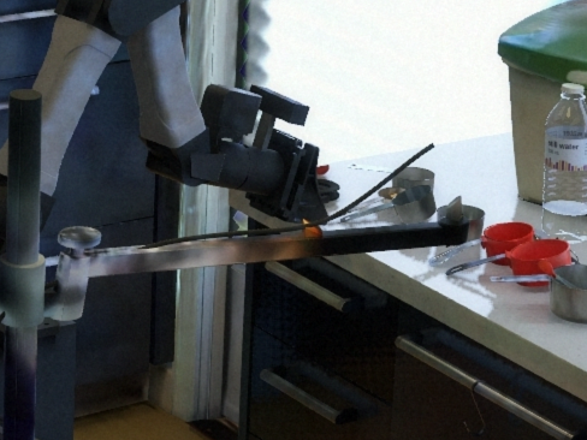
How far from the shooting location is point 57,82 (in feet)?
9.80

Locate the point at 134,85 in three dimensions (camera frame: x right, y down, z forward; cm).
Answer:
(-28.6, -24.0, 474.8)

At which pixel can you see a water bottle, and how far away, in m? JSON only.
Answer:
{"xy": [561, 149], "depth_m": 3.300}

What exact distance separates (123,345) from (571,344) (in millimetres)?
1994

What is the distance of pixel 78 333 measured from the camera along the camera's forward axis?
484.3 cm

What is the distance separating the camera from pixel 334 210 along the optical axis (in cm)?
341.4

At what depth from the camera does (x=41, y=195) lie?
9.814 ft

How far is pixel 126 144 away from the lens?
4.78 metres

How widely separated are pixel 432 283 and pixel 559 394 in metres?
0.25

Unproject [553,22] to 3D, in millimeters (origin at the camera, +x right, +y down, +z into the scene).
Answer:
(341, -259, 3463)

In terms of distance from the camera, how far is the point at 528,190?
3476 mm

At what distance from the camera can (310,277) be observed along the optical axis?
11.212 feet

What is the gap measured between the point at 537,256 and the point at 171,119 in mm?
483

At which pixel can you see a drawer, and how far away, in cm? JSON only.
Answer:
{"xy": [321, 421], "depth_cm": 344.9}

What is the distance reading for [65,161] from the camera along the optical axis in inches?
185.33
